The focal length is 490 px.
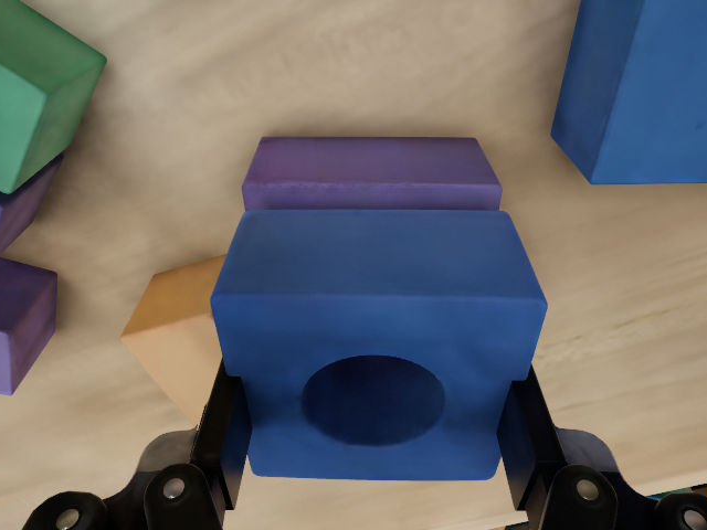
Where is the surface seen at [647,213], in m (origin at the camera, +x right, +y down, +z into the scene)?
(0.115, -0.020, 0.191)

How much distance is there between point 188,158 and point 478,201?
10.4cm

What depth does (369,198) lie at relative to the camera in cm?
14.4

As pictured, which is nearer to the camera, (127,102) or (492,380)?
(492,380)

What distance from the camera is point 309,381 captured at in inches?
5.67

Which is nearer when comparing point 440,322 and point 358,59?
point 440,322

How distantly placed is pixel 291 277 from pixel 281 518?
0.279 metres

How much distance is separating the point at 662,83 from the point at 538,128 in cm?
4.8

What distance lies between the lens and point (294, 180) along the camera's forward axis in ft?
0.474

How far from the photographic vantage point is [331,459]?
0.480 feet

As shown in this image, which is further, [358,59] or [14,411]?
[14,411]

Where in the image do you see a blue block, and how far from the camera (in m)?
(357,361), 0.167 m

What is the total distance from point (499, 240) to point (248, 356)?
69mm

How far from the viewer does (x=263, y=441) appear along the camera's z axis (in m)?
0.142

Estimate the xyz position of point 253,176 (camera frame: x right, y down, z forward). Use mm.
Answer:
(-30, -26, 147)

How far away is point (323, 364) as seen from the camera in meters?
0.121

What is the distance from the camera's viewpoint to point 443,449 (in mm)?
142

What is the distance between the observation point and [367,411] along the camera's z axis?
152mm
